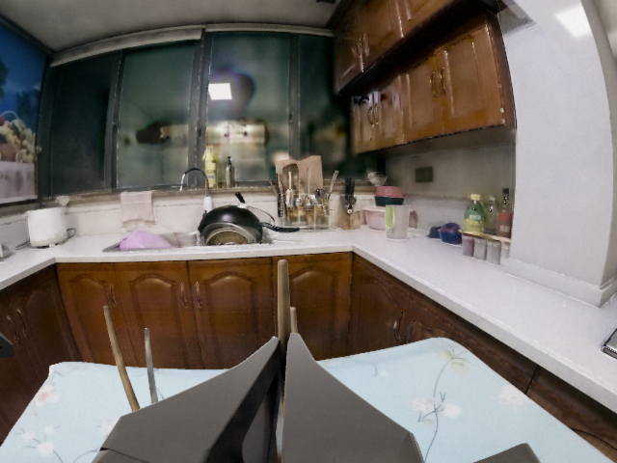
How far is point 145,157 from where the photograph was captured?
1604 mm

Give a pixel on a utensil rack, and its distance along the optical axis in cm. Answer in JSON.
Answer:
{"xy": [318, 215], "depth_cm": 156.3}

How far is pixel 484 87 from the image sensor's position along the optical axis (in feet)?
2.243

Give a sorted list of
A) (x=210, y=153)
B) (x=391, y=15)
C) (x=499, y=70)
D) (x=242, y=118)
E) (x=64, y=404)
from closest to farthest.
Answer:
(x=64, y=404) → (x=499, y=70) → (x=391, y=15) → (x=210, y=153) → (x=242, y=118)

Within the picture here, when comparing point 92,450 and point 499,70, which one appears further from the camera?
point 499,70

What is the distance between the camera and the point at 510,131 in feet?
2.302

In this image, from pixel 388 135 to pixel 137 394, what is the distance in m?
1.463

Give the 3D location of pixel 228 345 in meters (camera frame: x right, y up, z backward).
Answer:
(-0.374, -0.530, -1.159)

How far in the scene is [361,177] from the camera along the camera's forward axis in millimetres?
1971

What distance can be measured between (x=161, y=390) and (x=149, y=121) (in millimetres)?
1812

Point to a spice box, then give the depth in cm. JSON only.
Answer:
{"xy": [468, 249], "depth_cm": 93.1}

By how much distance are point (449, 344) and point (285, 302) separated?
0.517m

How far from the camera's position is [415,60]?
1.016 meters

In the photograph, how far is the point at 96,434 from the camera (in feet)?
0.722

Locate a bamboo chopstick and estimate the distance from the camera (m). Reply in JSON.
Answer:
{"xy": [124, 376], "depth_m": 0.141}

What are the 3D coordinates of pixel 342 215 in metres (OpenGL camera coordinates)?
(0.203, 0.094, -1.616)

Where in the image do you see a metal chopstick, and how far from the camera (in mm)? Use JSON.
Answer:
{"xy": [149, 363], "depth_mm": 137}

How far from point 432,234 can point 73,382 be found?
4.766 ft

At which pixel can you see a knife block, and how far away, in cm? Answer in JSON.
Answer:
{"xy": [344, 214], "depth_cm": 159.2}

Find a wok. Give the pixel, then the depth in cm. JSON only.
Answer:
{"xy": [232, 219], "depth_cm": 118.7}

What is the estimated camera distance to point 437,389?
35.2 cm

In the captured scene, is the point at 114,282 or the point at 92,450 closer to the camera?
the point at 92,450

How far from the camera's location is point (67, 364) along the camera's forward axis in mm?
337
